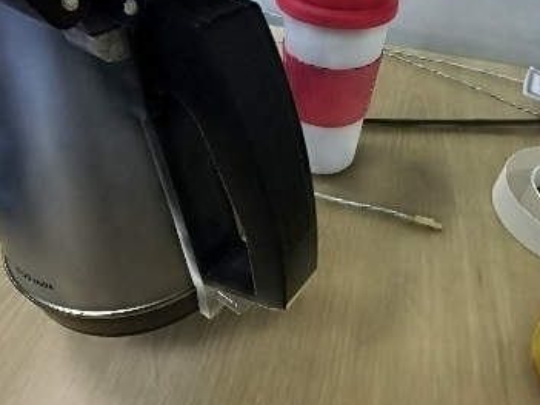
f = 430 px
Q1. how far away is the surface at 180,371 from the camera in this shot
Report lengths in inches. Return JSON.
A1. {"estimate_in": 11.4}

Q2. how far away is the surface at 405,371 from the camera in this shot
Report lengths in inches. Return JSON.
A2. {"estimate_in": 11.2}

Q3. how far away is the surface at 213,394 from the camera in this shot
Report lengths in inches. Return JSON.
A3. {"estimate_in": 11.0}

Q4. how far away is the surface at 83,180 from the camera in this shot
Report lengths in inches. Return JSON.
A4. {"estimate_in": 7.4}

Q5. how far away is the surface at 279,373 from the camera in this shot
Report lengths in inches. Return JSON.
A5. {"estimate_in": 11.3}

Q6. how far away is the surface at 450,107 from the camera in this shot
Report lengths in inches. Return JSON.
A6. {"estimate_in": 19.6}

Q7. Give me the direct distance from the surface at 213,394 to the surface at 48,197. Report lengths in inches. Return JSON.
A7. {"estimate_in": 6.2}

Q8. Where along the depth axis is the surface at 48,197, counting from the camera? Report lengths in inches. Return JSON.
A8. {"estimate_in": 7.6}

